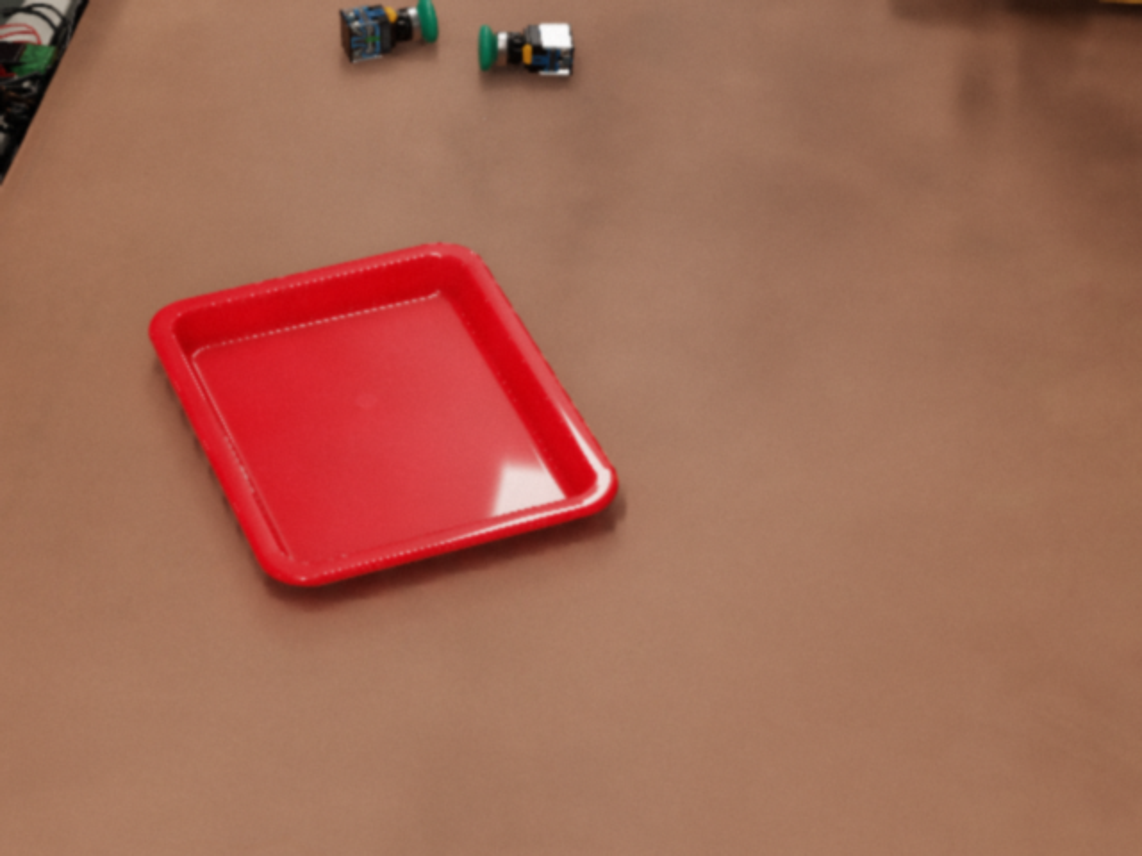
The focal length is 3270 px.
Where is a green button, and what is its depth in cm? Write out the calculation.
Pixel: (543, 50)
Edges: (478, 49), (574, 49)
Apparent size = 574 - 478 = 96 px
Physical size ≈ 8.0 cm
Distance = focal length * physical size / apparent size = 3270 * 8.0 / 96 = 272.5 cm
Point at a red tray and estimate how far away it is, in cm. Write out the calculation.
Pixel: (316, 403)
Edges: (205, 454), (549, 365)
Apparent size = sqrt((549 - 205)^2 + (454 - 365)^2) = 355 px
Physical size ≈ 26.2 cm
Distance = focal length * physical size / apparent size = 3270 * 26.2 / 355 = 241.3 cm
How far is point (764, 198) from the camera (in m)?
2.605
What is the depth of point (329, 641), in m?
2.209
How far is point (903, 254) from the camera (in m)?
2.551
